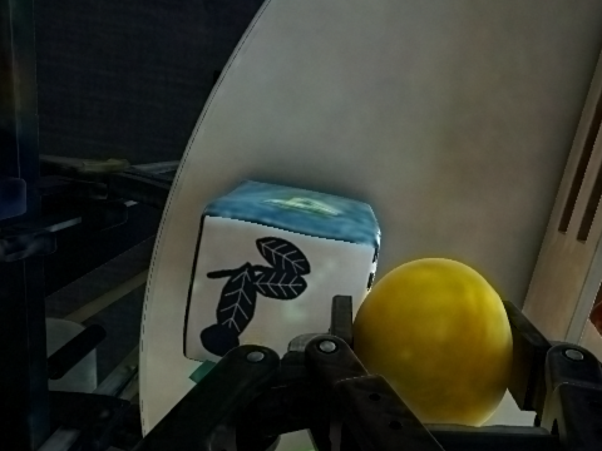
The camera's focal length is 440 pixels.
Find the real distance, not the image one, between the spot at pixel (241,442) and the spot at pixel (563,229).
Somewhere around 0.225 m.
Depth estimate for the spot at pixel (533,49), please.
Roughly 0.243 m from the viewpoint.
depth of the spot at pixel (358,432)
That's 0.078 m.
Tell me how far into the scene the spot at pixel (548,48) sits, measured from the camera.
Depth: 0.242 m.
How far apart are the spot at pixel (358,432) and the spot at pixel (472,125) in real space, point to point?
approx 0.218 m
